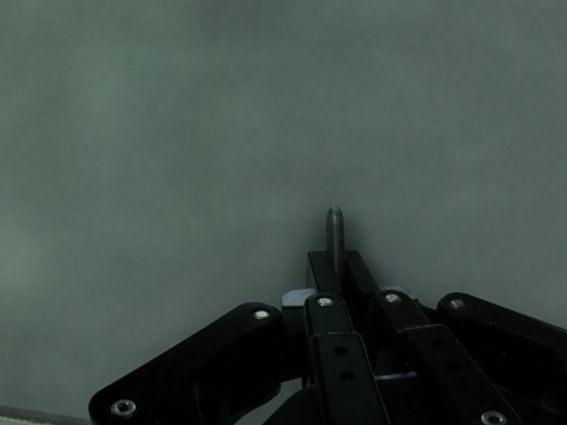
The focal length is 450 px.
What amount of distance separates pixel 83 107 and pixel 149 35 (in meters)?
0.047

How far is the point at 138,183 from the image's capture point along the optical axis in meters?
0.179

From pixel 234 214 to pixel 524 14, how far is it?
20.2 centimetres

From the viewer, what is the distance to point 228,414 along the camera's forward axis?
107 millimetres

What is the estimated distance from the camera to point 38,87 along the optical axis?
0.608 ft

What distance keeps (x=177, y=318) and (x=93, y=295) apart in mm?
35

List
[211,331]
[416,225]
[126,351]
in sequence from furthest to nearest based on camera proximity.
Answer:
[416,225]
[126,351]
[211,331]

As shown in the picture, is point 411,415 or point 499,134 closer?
point 411,415

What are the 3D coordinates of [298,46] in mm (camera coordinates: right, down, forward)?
(7, -77, 199)

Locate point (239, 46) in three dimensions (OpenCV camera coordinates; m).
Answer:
(-0.020, -0.077, 0.197)

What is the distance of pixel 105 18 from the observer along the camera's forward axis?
0.196 metres

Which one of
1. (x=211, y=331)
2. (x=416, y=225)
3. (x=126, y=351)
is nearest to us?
(x=211, y=331)

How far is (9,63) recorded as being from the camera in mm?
187

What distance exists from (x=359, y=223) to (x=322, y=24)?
9.8cm

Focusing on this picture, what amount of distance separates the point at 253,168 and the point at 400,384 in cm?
11.4

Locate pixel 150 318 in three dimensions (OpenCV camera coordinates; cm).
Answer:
(-5.1, 4.2, 16.7)

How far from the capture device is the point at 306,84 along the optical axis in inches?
7.67

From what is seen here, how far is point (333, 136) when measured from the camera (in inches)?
7.48

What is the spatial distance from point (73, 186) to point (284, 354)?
0.383 feet

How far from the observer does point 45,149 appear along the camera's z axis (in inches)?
7.04

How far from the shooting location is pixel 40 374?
6.18 inches
